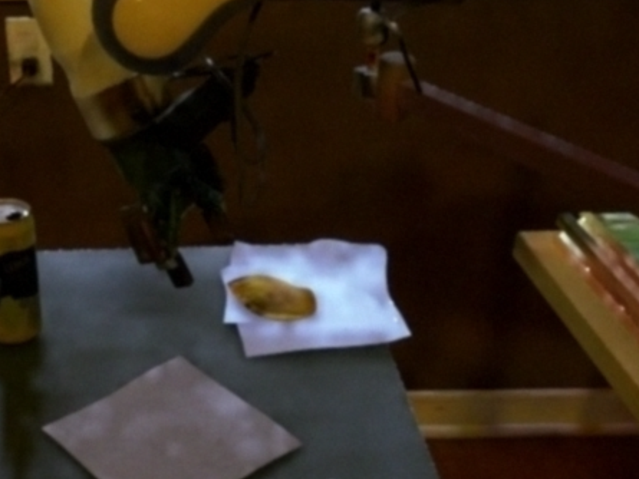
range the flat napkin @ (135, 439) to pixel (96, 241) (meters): 0.98
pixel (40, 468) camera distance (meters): 0.83
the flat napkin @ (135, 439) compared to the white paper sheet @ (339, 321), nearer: flat napkin
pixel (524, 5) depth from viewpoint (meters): 1.70
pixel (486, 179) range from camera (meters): 1.85
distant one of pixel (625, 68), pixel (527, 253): pixel (625, 68)
